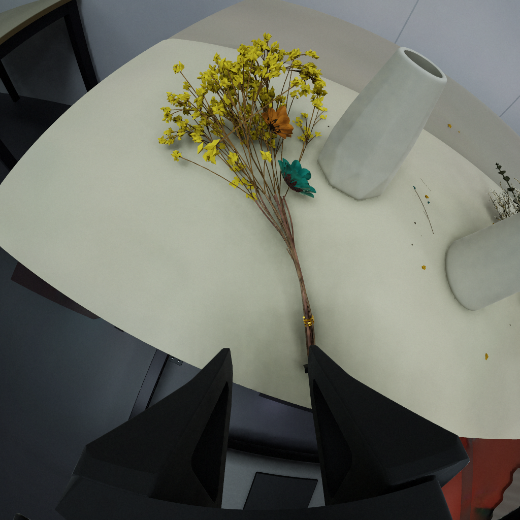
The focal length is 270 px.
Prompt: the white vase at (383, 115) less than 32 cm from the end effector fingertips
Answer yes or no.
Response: Yes

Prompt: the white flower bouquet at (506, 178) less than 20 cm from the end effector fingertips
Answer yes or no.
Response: No

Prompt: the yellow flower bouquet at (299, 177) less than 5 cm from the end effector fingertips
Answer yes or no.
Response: No

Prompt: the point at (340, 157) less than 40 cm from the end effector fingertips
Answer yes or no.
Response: Yes

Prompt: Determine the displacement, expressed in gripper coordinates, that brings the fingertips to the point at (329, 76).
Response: Right: 9.2 cm, up: 20.9 cm, forward: 30.8 cm

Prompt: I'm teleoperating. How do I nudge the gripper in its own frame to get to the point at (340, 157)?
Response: Right: 6.2 cm, up: 8.3 cm, forward: 14.1 cm

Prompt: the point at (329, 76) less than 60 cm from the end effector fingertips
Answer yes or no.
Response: Yes

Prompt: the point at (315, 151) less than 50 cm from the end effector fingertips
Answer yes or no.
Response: Yes

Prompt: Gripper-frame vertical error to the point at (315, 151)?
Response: Up: 8.8 cm

